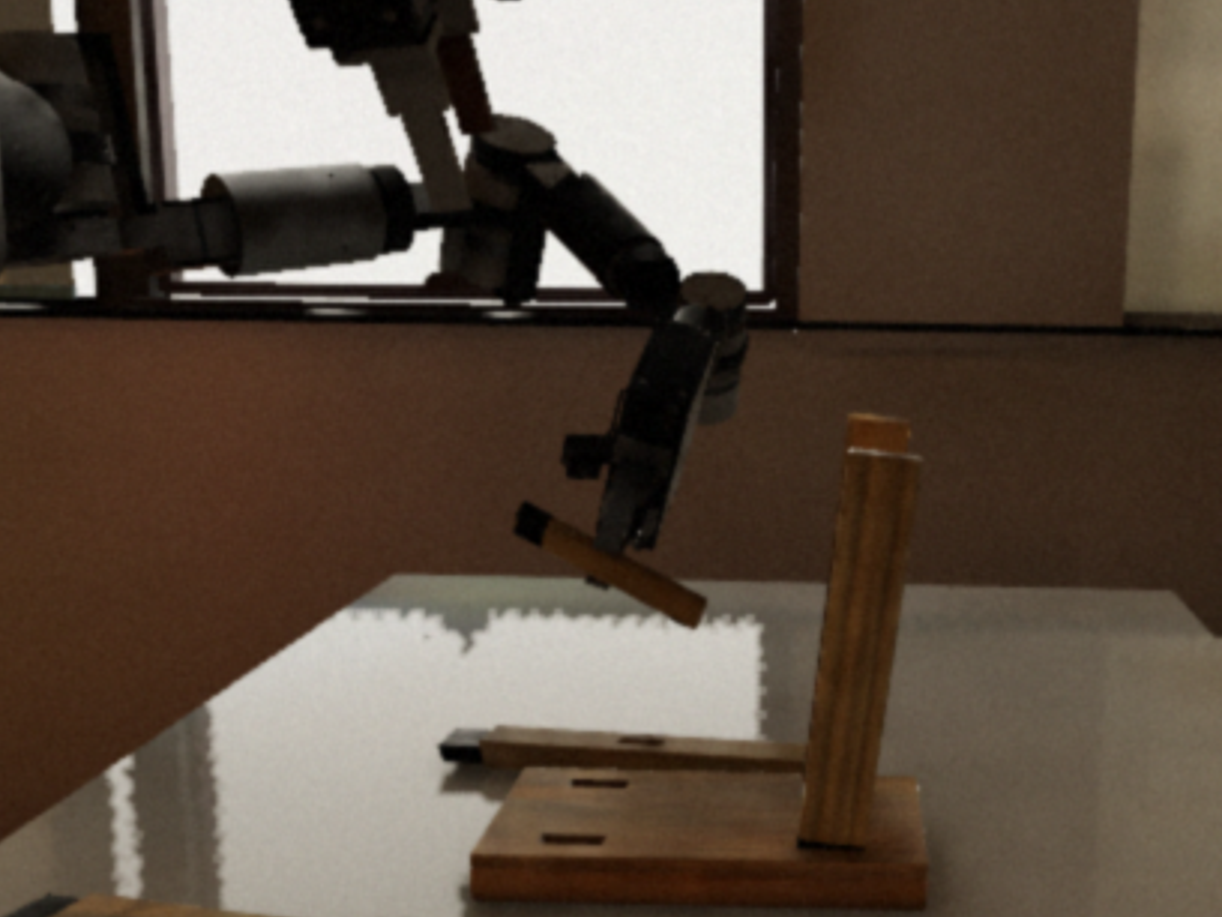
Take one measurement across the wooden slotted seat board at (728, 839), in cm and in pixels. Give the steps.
Physical span ≈ 23.1 cm
Edges: (482, 834), (925, 843)
Span in pixels = √((925 - 482)² + (843 - 834)²) = 443 px
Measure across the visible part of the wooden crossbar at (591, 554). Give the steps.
Physical span ≈ 13.8 cm
Edges: (515, 513), (703, 616)
Span in pixels = √((703 - 515)² + (616 - 513)²) = 214 px
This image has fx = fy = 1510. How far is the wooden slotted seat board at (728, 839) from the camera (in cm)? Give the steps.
Distance from the camera = focal length · physical span / span in pixels = 1510 · 23.1 / 443 = 78.7 cm
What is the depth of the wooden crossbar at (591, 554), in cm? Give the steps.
Distance from the camera = focal length · physical span / span in pixels = 1510 · 13.8 / 214 = 97.4 cm
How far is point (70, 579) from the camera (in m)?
2.411
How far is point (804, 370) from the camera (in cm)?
231.8
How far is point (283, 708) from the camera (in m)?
1.088
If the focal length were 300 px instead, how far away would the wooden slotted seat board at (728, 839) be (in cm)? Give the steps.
Distance from the camera = focal length · physical span / span in pixels = 300 · 23.1 / 443 = 15.6 cm
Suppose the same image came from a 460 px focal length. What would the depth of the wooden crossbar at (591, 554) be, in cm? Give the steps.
Distance from the camera = focal length · physical span / span in pixels = 460 · 13.8 / 214 = 29.7 cm
